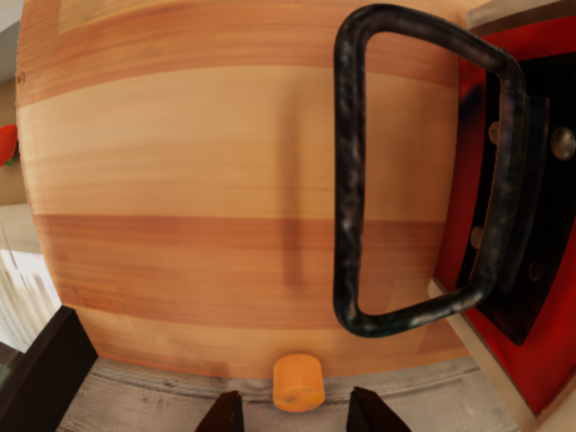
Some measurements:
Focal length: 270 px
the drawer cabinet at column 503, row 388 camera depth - 5.9 cm.
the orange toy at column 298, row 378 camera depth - 12.3 cm.
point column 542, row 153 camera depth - 5.2 cm.
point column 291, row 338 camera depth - 13.7 cm.
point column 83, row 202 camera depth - 10.8 cm.
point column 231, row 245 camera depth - 11.7 cm.
